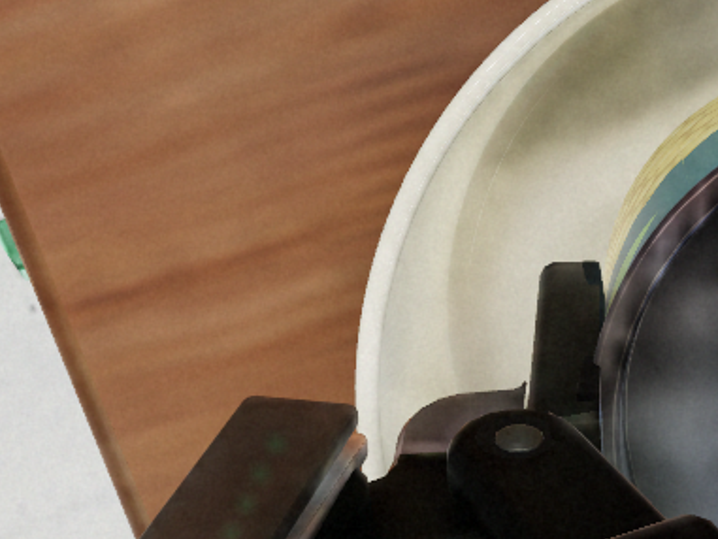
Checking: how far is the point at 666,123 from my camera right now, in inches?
8.7 inches
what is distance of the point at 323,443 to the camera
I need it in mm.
115 millimeters
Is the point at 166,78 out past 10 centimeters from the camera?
yes
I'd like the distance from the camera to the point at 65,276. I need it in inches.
9.8 inches
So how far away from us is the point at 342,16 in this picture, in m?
0.231 meters
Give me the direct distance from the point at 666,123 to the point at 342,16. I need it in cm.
5.6 centimeters
